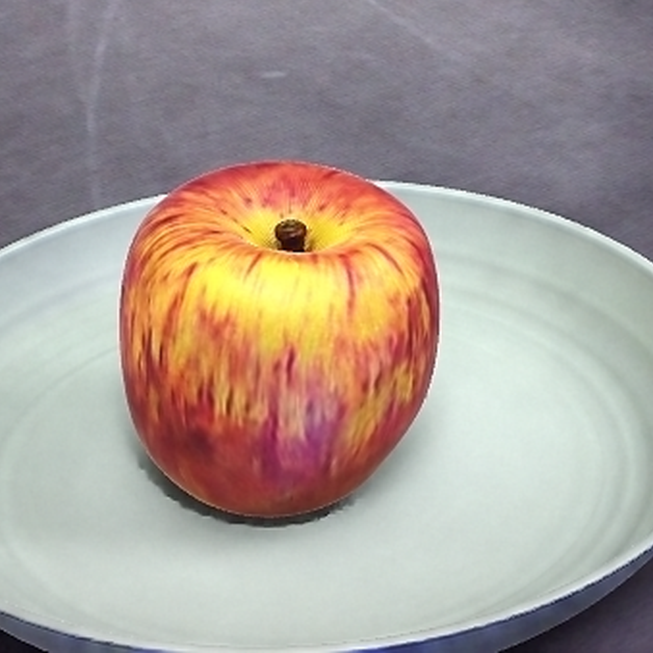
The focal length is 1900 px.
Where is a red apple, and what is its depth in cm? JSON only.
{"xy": [328, 313], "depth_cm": 38.4}
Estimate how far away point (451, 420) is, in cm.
44.8
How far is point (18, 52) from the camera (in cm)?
68.0
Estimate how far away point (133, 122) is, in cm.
62.1
